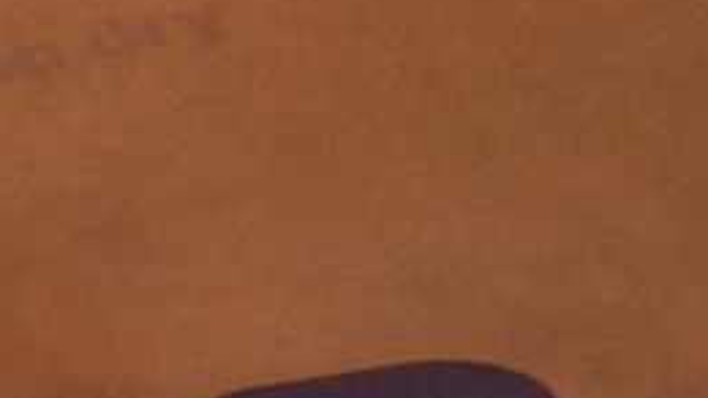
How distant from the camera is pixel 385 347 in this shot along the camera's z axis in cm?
20.8

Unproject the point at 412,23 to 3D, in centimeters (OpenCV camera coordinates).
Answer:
(0.5, -1.6, 15.2)

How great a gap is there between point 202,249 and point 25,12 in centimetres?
4.4

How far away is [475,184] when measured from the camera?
17.5 cm

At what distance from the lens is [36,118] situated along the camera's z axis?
166 mm

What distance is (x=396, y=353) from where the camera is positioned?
0.209 m

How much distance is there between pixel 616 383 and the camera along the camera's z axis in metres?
0.216

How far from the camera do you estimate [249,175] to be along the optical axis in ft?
0.572

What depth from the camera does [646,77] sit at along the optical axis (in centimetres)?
15.9

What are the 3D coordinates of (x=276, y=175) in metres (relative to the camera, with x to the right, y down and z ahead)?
(-0.008, -0.002, 0.174)

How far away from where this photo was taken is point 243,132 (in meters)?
0.167

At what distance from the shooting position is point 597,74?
15.9 cm

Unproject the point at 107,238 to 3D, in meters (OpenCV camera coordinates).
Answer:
(-0.027, 0.004, 0.185)

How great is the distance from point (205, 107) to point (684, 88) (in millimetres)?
46
